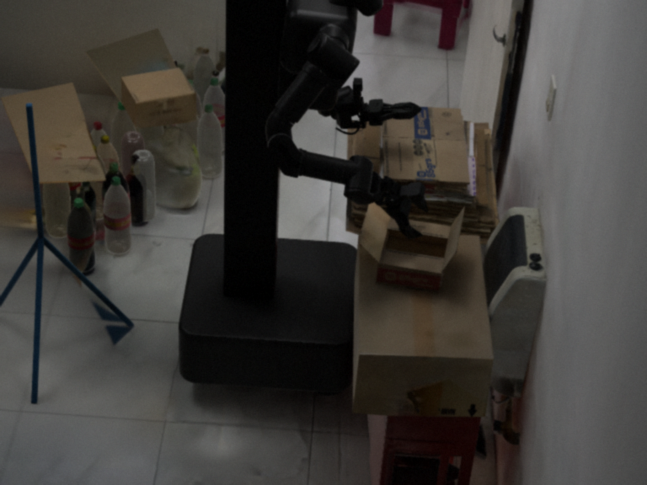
<question>Estimate depth: the large cardboard box near 449,368. In meters, please. Roughly is fine.</question>
<answer>4.2 m.</answer>
<question>I'd like to know the distance between the clear bottle near 115,228 and the wall heater near 499,266. In meters, please. Roughly is fine.</question>
<answer>1.8 m.</answer>
<question>Please tell me whether the wall heater near 499,266 or the upturned bottle near 145,177 is farther from the camera.</question>
<answer>The upturned bottle.</answer>
